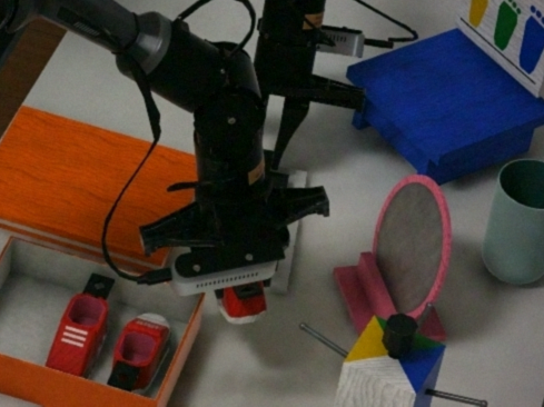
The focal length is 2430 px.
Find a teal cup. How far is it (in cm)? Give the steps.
Location: (506, 252)
Opposite edges: (511, 283), (541, 161)
Span in pixels = sqrt((541 - 511)^2 + (283 - 161)^2) = 126 px
Real span ≈ 11.9 cm
Distance = focal length * real span / span in pixels = 2430 * 11.9 / 126 = 229.5 cm
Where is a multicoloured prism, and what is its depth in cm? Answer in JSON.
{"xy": [386, 348], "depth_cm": 193.4}
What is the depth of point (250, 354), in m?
2.200
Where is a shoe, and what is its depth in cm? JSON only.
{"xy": [86, 336], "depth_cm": 213.5}
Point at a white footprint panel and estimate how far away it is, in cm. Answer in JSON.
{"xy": [492, 18], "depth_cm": 241.5}
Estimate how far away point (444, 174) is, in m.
2.396
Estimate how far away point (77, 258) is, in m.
2.200
